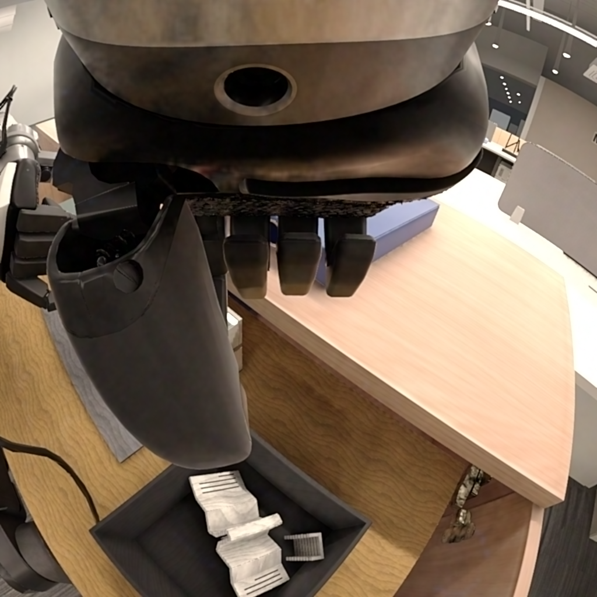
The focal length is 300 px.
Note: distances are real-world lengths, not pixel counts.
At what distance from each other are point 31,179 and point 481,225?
60.7cm

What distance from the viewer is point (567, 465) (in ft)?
0.504

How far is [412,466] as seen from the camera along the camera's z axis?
25.9 cm

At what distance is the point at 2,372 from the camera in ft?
0.796

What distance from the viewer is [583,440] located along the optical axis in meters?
0.788

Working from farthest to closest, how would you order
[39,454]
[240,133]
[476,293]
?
[476,293]
[39,454]
[240,133]

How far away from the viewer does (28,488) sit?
0.169m

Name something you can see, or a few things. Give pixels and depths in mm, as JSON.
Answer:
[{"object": "staples", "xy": [313, 544], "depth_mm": 177}, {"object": "crumpled sheet", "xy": [249, 552], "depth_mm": 167}]

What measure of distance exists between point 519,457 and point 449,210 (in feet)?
1.368

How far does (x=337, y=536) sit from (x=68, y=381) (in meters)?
0.314

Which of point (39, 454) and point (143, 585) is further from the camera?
point (143, 585)

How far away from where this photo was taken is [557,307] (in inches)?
12.29

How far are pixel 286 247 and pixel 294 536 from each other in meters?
0.219

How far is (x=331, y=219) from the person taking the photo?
119 millimetres

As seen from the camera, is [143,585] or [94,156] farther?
[143,585]

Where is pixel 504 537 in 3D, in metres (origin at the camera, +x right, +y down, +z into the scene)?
(0.175, 0.203, 0.158)

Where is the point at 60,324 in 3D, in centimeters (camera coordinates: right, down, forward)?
(-31.1, 3.4, 31.0)

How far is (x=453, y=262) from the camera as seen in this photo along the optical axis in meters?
0.338
